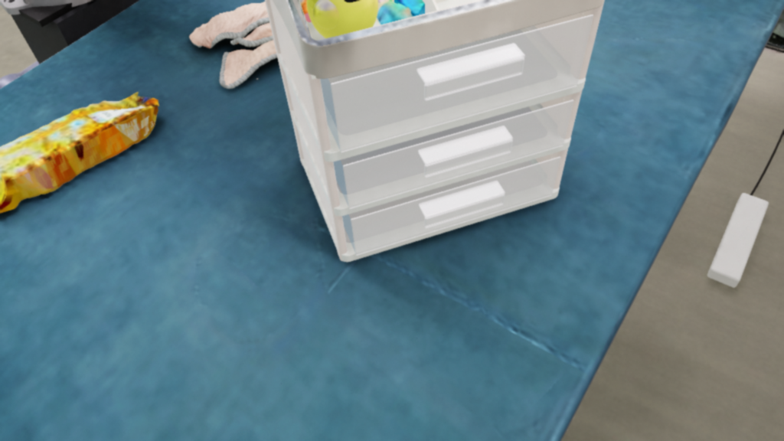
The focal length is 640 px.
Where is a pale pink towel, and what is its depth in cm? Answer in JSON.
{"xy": [229, 22], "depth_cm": 75.1}
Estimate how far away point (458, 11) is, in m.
0.391
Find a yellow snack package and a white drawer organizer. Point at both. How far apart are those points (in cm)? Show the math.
Yellow snack package: pixel (64, 140), depth: about 61.1 cm
White drawer organizer: pixel (478, 116), depth: about 46.9 cm
Difference across the image: about 37.5 cm
Depth difference = 61.1 - 46.9 = 14.2 cm
Straight-line distance = sqrt(difference across the image^2 + depth difference^2) = sqrt(37.5^2 + 14.2^2) = 40.1 cm
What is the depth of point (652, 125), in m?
0.639
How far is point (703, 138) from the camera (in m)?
0.624
